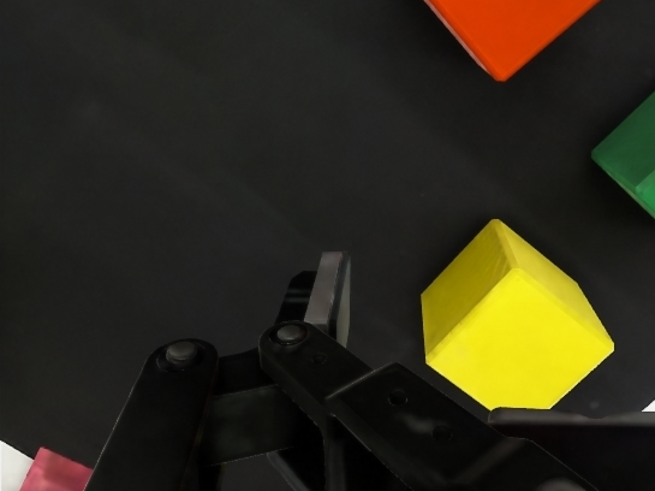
how far till the fingertips are even with the yellow cube at pixel (507, 337)
(in centimeters) Number only.
3.1
can u tell if the surface at (67, 128) is left or right of gripper
left
sideways + vertical offset from gripper axis to the yellow cube at pixel (507, 337)
(in centimeters)
right by 1.0, down by 4.3
Going 10 cm along the direction the fingers point: short of the surface at (67, 128) still? Reply YES or NO.
NO
How far up or down in the gripper frame must the TCP shift to be aligned with the surface at (67, 128), in centimeters?
up by 2.1
